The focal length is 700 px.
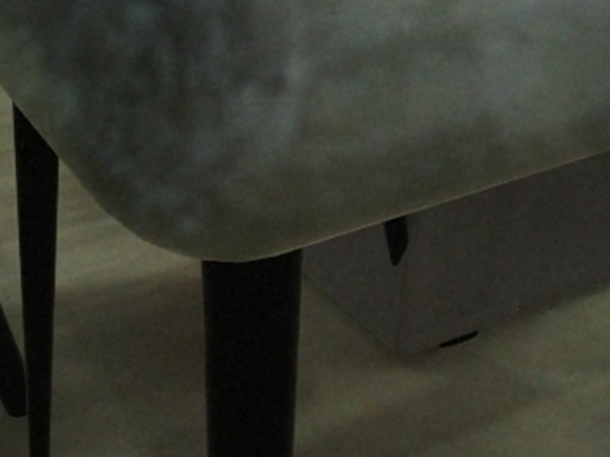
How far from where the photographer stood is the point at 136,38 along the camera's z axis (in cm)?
10.6

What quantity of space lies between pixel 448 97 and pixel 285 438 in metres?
0.106

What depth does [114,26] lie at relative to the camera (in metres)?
0.107

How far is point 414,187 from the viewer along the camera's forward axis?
0.139 meters

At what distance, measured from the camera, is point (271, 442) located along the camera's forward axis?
188 mm

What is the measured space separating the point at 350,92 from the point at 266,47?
0.017 meters

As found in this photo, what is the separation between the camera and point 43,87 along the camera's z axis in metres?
0.131

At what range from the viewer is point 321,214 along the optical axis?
0.424ft

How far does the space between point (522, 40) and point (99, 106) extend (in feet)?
0.247

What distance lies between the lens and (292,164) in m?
0.118

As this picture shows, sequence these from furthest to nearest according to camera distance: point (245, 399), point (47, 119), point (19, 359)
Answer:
1. point (19, 359)
2. point (245, 399)
3. point (47, 119)

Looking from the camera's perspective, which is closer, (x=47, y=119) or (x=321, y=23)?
(x=321, y=23)

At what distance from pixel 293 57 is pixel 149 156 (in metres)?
0.028

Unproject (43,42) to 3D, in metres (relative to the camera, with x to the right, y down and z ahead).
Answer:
(-0.046, -0.033, 0.121)

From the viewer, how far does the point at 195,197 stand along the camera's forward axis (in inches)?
4.64

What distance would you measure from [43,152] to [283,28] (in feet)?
1.039

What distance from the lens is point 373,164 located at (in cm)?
12.7

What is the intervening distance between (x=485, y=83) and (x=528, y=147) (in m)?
0.025

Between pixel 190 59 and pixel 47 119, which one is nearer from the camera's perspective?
pixel 190 59

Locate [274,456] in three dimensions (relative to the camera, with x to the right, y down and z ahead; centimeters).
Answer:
(-0.8, 6.3, 19.0)

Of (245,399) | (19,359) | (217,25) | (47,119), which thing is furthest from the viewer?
(19,359)

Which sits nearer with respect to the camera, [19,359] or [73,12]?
[73,12]

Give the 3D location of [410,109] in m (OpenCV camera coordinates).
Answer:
(0.018, -0.020, 0.125)
